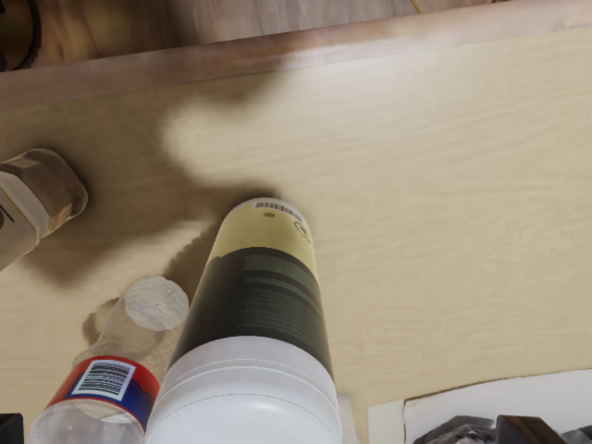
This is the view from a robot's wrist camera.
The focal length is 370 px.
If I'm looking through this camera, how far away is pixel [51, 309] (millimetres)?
Looks like 367 mm.
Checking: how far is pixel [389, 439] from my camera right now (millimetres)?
I'd estimate 460 mm.
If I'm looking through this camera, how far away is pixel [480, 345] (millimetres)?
I'd estimate 411 mm.
